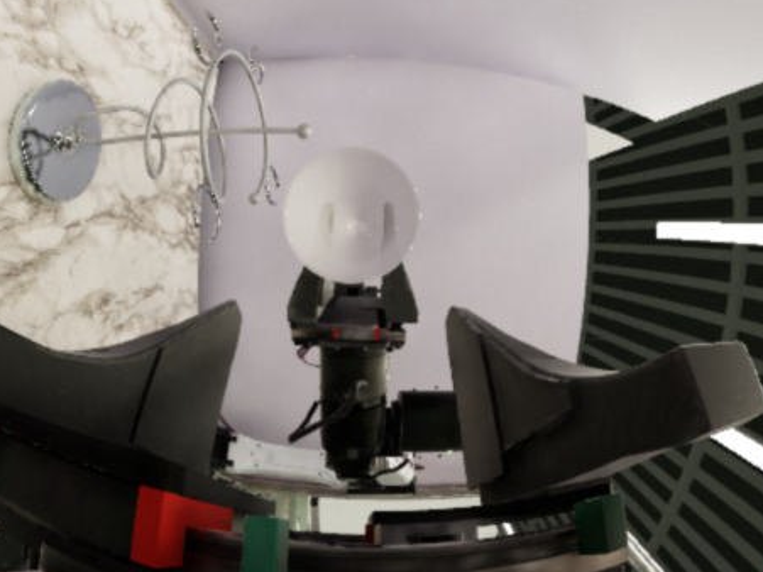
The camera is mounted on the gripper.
What left-right shift would put the TCP in line with the clear wine glass at <374, 219> in millimetres?
Answer:
12 mm to the right
Measured only along the gripper's pointing direction, how far away from the fingertips is the clear wine glass at <374, 219>?
A) 100 mm
B) 71 mm
C) 140 mm
Answer:
A
Distance of the silver wine glass rack at <56, 109> from the gripper fingertips?
A) 208 mm
B) 404 mm
Answer:
B
How much do the fingers need to go left or right to get in line with the spot at <22, 102>?
A) 346 mm to the left
B) 346 mm to the right
Answer:
A
Please report the distance between the fingertips and the spot at <16, 110>.
A) 400 mm
B) 188 mm
C) 129 mm
D) 274 mm
Answer:
A
For the spot at <36, 275>, what's the left/right correction for the gripper?
A) 364 mm to the right
B) 364 mm to the left
Answer:
B
